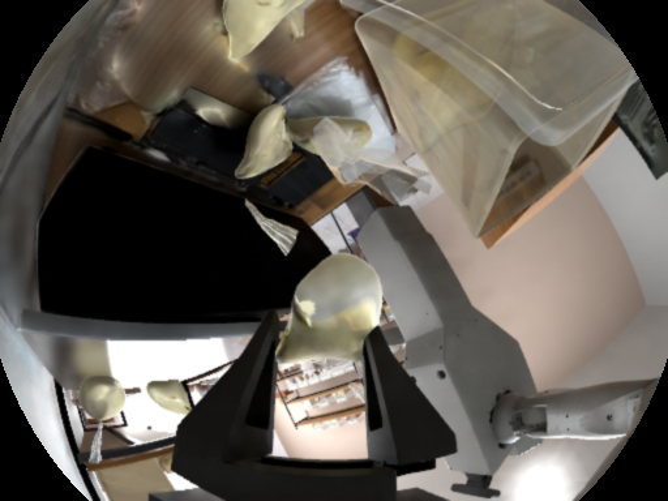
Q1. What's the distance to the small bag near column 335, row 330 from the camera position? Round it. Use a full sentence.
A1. The z-distance from the camera to the small bag near column 335, row 330 is 0.09 meters.

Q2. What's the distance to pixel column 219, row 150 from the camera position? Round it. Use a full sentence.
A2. The z-distance from the camera to pixel column 219, row 150 is 0.23 meters.

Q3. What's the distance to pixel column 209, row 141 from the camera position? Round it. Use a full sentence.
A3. The z-distance from the camera to pixel column 209, row 141 is 0.21 meters.

